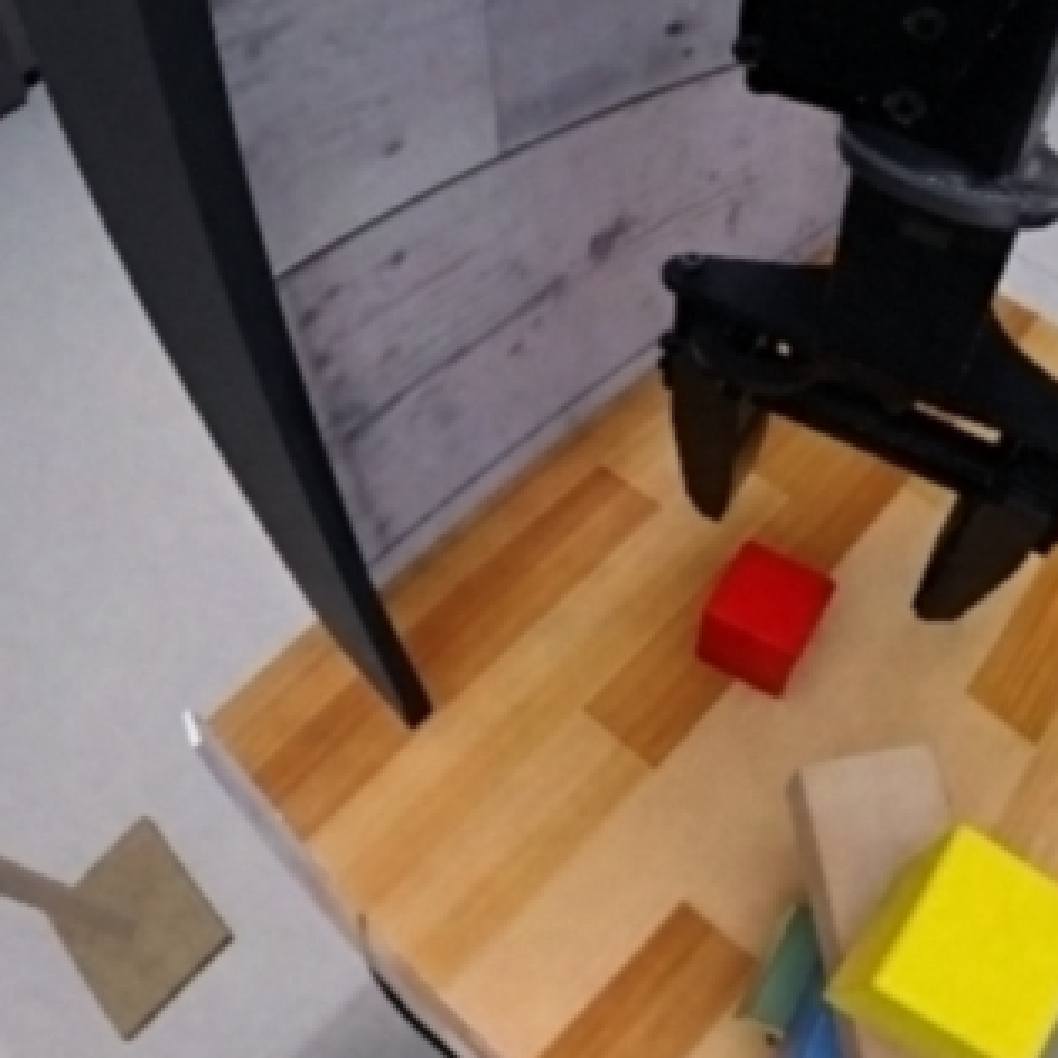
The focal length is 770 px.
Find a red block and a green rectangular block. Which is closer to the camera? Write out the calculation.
Red block: pixel (780, 589), depth ≈ 21.5 cm
Green rectangular block: pixel (797, 932), depth ≈ 16.8 cm
Depths: 16.8 < 21.5
Closer: green rectangular block
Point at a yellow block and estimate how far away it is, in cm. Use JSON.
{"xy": [982, 979], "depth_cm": 9.5}
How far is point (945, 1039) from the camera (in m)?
0.095
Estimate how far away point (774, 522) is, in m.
0.263
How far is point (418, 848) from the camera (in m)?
0.208
